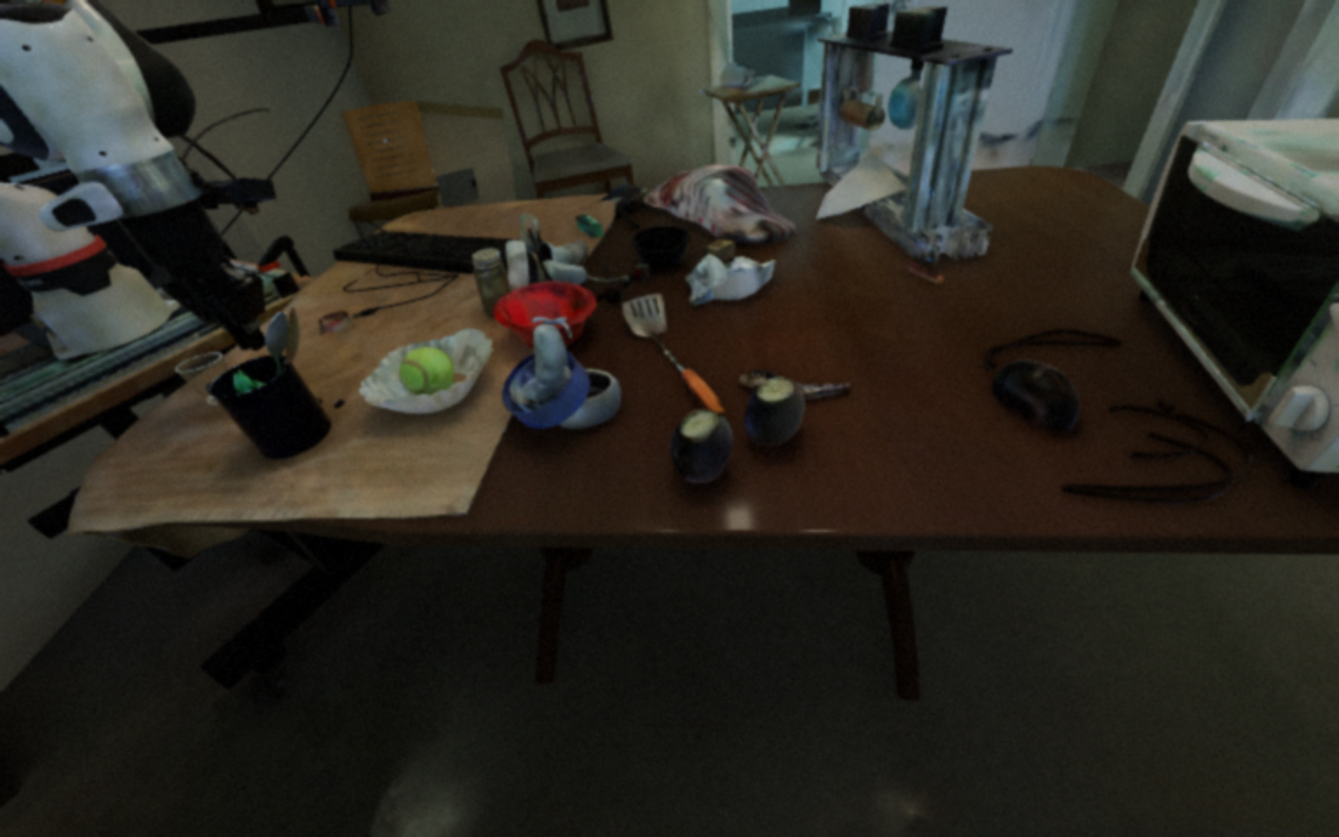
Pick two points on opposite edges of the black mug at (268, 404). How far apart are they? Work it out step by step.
Real size ≈ 12.4 cm
Opposite edges: (240, 362), (302, 453)
Size in pixels = √((302 - 240)² + (453 - 362)²) = 110 px
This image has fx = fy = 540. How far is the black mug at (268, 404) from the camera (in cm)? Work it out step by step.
Distance from the camera = focal length × real size / size in pixels = 540 × 12.4 / 110 = 60.9 cm
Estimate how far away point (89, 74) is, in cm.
50.2
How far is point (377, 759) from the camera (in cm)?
111.7
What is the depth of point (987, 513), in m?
0.480
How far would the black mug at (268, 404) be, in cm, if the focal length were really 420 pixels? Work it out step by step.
Distance from the camera = focal length × real size / size in pixels = 420 × 12.4 / 110 = 47.3 cm
